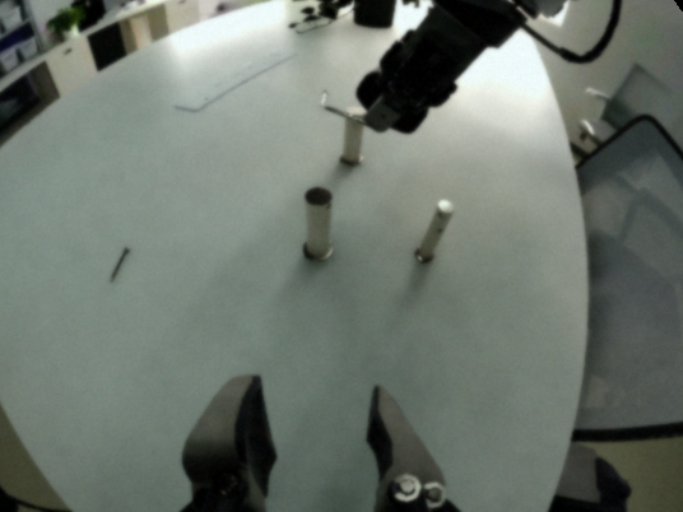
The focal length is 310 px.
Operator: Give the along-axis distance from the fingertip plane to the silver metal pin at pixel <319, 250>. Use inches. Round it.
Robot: About 6 in
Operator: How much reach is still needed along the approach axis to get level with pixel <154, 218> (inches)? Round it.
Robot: About 8 in
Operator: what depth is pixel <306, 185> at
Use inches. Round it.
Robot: About 12 in
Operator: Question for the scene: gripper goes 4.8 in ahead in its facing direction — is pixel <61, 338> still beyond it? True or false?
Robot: False
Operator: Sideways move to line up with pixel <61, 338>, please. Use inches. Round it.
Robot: Left: 10 in
